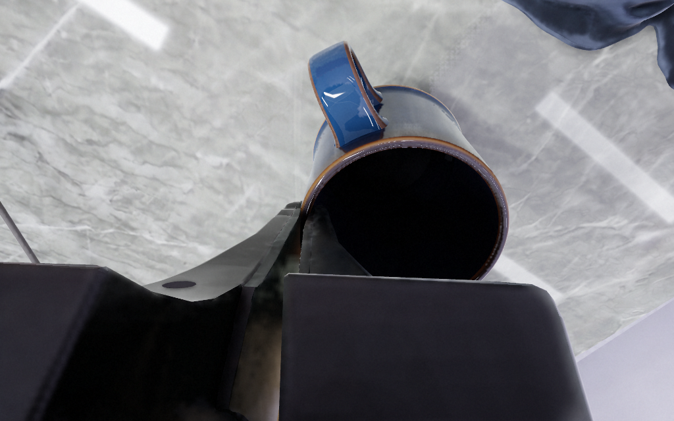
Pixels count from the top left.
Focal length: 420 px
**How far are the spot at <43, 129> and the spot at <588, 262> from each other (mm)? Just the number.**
333

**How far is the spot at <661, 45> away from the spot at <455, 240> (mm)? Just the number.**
143

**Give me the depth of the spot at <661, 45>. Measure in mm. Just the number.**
197

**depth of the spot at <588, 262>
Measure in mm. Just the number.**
270

